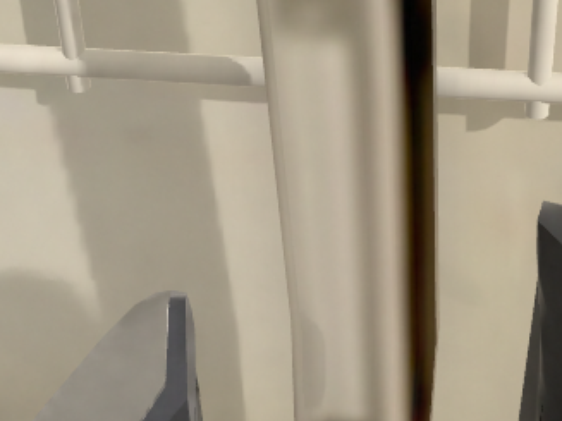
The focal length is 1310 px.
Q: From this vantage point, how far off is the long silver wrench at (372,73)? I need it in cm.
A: That's 13.3 centimeters.
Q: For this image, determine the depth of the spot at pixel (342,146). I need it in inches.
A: Close to 5.5 inches.
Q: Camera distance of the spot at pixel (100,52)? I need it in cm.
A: The spot at pixel (100,52) sits about 16.7 centimeters away.
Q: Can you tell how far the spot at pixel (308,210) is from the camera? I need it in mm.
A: It's 144 millimeters away.
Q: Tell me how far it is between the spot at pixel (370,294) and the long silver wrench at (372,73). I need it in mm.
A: Roughly 29 millimeters.
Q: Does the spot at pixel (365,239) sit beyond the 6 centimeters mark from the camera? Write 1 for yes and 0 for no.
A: 1
